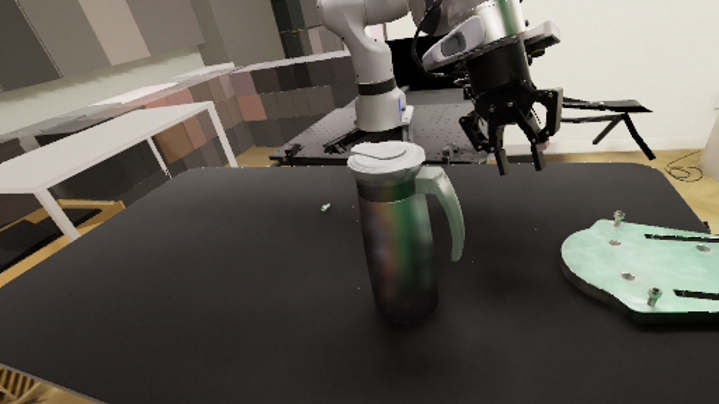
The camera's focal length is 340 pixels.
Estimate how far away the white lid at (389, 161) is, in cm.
38.4
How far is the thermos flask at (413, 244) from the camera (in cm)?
41.5
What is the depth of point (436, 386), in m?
0.388
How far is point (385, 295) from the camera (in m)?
0.445
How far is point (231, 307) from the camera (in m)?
0.554
